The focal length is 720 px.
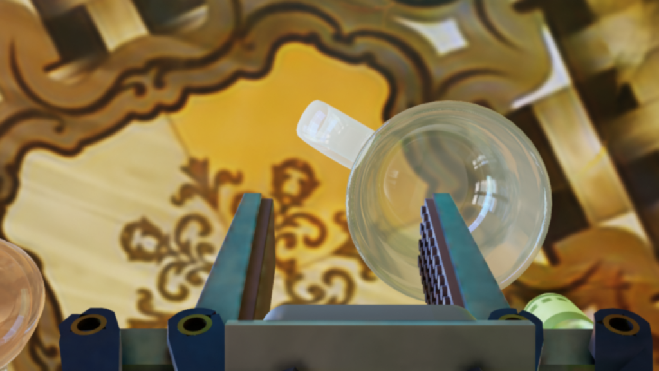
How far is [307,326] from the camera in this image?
0.205 ft

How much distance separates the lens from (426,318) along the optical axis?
0.072m

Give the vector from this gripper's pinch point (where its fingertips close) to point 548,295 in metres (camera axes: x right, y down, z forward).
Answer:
(0.102, 0.041, 0.162)

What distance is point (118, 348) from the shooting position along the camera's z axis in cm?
11.9

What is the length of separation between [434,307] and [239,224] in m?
0.095

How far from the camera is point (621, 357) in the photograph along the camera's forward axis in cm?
11.8

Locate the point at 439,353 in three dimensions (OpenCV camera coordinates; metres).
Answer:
(0.010, 0.015, 0.062)

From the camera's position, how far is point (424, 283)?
0.574ft

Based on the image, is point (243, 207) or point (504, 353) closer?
point (504, 353)

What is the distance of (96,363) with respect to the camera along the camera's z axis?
11.5cm

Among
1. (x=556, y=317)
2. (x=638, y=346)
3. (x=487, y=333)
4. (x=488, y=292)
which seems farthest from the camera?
(x=556, y=317)

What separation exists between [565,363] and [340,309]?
0.062m

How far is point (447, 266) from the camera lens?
5.98 inches

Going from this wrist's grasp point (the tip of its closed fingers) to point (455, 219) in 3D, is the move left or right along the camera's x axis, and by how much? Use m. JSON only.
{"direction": "right", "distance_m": 0.025}

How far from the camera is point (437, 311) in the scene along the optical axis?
76 mm

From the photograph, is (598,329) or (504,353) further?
(598,329)

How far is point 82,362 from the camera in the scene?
11.6 cm

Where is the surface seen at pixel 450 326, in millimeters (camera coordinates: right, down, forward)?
(10, 12, 62)

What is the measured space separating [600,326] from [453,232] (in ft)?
0.150

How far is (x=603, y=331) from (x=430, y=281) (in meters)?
0.051

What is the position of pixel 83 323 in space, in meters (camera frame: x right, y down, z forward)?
(-0.043, 0.024, 0.126)

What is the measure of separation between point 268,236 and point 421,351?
0.354 feet

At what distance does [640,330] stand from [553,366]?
0.016m

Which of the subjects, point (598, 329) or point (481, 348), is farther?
point (598, 329)

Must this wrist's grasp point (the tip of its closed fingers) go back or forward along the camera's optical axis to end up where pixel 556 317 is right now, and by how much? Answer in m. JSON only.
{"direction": "forward", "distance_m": 0.126}

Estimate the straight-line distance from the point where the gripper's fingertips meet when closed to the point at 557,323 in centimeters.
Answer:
15.9

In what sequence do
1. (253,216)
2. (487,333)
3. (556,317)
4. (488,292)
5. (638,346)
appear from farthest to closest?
(556,317) > (253,216) > (488,292) > (638,346) > (487,333)
